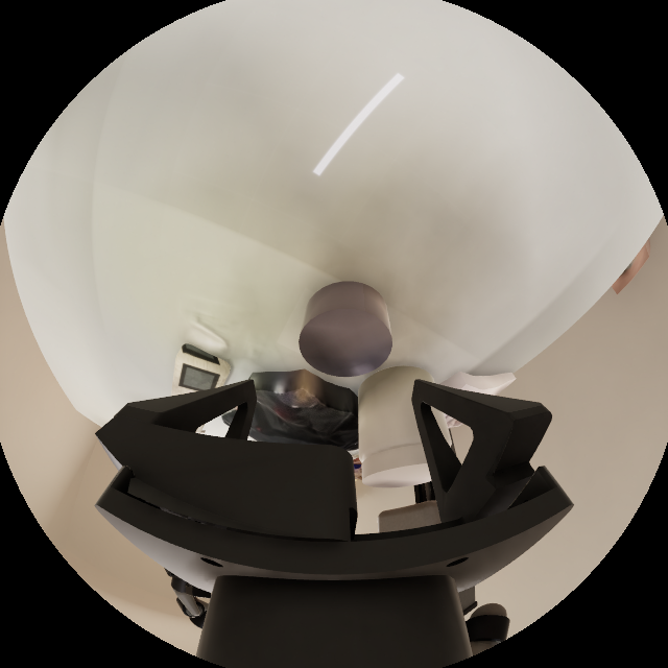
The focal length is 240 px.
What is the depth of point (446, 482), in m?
0.08
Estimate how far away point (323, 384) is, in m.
0.20
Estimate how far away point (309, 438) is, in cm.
21.8
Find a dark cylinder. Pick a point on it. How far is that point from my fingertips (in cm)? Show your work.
Where the fingertips would meet: pixel (334, 391), depth ≈ 12.9 cm
Dark cylinder: pixel (333, 329), depth ≈ 13.1 cm
Forward = object depth − fingertip depth = 13.1 − 12.9 = 0.2 cm
Right of the fingertips ≈ 0.0 cm
Down from the fingertips ≈ -3.4 cm
Total distance = √(forward² + right² + down²) = √(0.2² + 0.0² + (-3.4)²) = 3.4 cm
